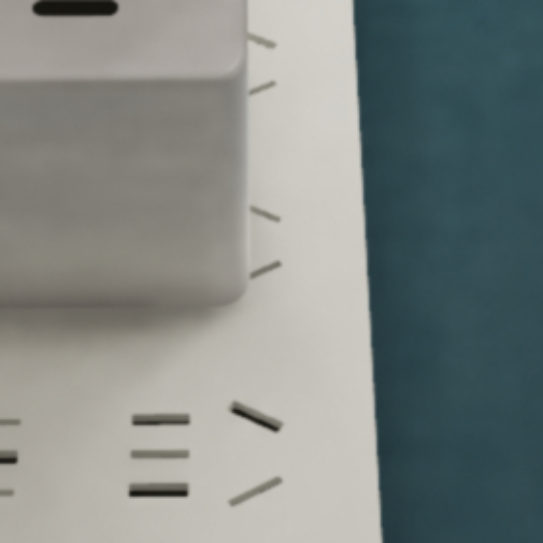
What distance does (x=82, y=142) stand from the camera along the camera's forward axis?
0.963ft

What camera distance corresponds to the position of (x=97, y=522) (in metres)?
0.296

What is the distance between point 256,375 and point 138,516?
0.101 feet

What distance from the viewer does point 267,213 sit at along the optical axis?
336 mm

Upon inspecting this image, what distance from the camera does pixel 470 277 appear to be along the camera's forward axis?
36.6cm

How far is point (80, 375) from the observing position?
31.4 centimetres

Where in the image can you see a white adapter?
[49,68]

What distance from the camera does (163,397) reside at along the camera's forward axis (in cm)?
31.1

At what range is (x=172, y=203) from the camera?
304 millimetres

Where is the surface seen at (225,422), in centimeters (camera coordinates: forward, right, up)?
(30.8, -0.7, -2.3)

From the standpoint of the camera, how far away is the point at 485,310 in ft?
1.183

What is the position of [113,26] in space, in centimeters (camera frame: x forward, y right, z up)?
(29.1, -2.3, 3.5)
